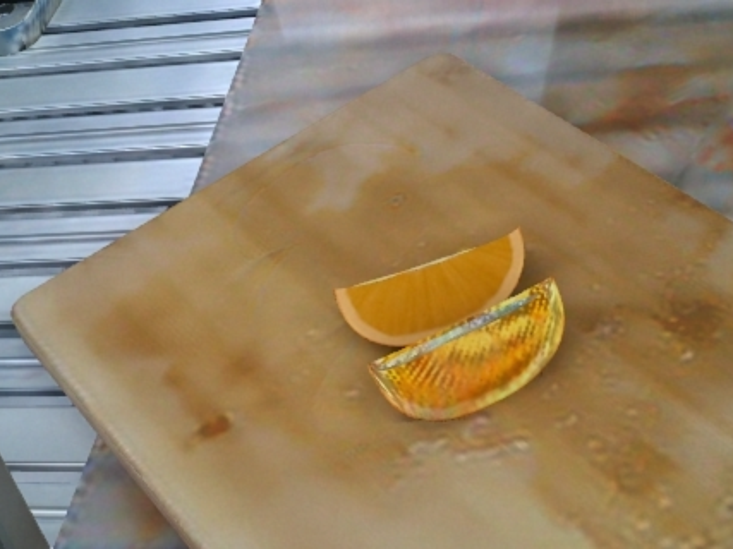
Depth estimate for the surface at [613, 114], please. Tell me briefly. Approximately 68.4 centimeters.
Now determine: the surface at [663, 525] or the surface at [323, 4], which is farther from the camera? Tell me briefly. The surface at [323, 4] is further.
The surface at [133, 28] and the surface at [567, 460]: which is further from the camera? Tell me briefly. I'd go with the surface at [133, 28].
